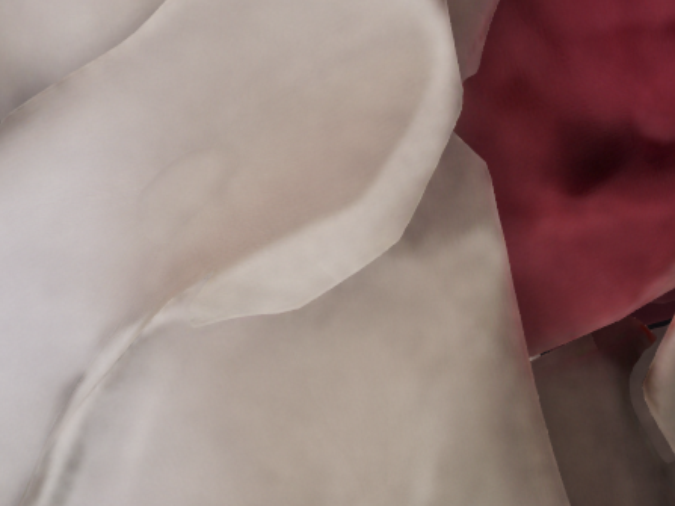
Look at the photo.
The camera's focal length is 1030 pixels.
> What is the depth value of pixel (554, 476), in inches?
7.7 in
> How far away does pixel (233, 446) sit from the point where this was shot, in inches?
6.9 in
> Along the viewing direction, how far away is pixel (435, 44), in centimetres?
14.6 cm
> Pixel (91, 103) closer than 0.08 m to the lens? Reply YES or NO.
NO
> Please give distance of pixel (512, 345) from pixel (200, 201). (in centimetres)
6.3 cm
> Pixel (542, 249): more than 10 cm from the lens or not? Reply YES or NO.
YES
